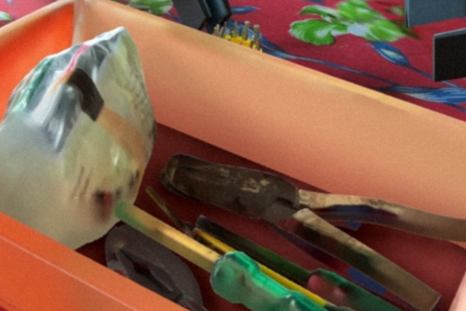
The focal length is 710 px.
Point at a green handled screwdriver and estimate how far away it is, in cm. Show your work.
Location: (239, 275)
Edges: (221, 296), (247, 256)
Apparent span = √((247 - 221)² + (296 - 256)²) = 48 px
Actual span ≈ 2.2 cm
Distance = focal length × actual span / apparent span = 710 × 2.2 / 48 = 32.5 cm
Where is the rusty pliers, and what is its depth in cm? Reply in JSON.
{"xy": [200, 175], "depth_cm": 38.0}
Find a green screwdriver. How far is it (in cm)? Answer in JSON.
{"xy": [354, 296], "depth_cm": 32.3}
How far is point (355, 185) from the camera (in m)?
0.398
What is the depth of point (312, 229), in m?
0.350
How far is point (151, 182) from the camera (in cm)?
40.2
